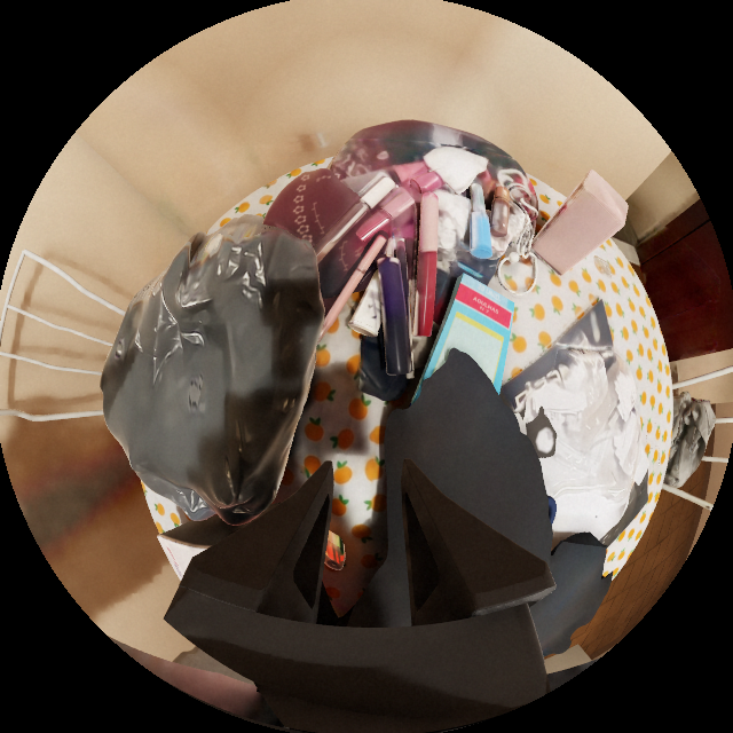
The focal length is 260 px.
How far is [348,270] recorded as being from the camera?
0.220 m

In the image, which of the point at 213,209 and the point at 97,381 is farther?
the point at 213,209

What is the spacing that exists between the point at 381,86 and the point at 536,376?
2.789 feet

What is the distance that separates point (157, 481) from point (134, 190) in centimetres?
126.5

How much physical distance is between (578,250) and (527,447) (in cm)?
20.5

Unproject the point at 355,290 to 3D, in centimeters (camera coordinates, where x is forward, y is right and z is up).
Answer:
(22.9, -1.0, 7.0)

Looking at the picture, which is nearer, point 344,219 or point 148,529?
point 344,219

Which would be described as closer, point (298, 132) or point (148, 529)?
point (298, 132)

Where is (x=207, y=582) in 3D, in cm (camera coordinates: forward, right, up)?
(3.0, -3.1, -4.2)

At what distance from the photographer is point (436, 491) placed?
2.82 inches

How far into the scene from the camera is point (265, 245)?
18.6 cm

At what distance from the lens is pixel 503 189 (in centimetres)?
19.1

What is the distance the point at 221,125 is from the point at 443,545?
106.0 cm

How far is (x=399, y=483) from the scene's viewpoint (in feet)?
0.616

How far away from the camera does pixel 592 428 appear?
7.51 inches

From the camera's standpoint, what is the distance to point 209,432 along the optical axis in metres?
0.151

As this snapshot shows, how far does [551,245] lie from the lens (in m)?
0.209
